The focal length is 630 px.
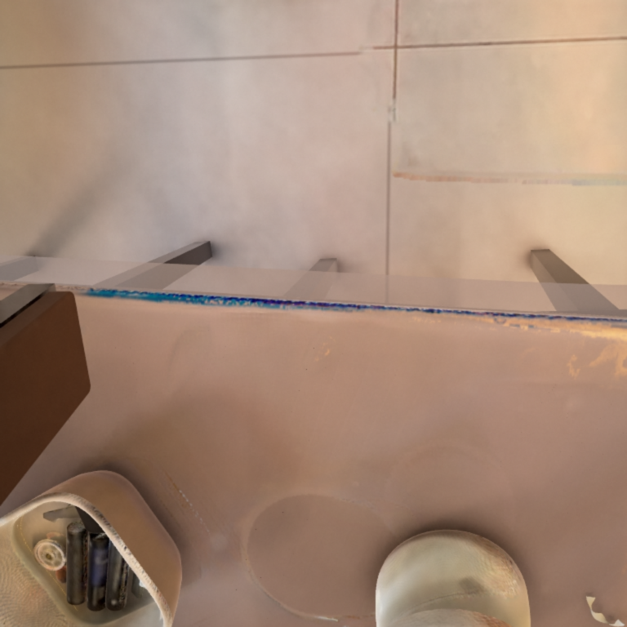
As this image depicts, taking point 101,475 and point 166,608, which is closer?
point 166,608

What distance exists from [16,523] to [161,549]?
81 millimetres

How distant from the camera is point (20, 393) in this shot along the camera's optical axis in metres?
0.07

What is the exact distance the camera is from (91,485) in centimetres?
28.1

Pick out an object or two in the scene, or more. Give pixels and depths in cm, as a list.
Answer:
- battery [99, 593]: 31.6 cm
- small bobbin [55, 549]: 31.5 cm

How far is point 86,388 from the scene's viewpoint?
0.288 feet

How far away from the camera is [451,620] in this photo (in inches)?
8.86

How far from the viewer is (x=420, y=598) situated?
0.25 metres

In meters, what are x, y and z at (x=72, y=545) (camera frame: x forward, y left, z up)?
(0.309, 0.118, -0.113)

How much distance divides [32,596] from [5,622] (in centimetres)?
1.7

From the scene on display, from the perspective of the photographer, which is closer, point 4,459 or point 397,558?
point 4,459

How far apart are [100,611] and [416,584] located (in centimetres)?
17.2

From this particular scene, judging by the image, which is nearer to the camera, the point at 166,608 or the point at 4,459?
the point at 4,459

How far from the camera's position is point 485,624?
0.733 ft

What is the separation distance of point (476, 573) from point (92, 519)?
0.589 ft

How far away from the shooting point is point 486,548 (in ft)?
0.89

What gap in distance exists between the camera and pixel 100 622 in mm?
325

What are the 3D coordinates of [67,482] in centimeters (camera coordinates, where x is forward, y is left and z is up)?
(28.3, 11.0, -7.6)
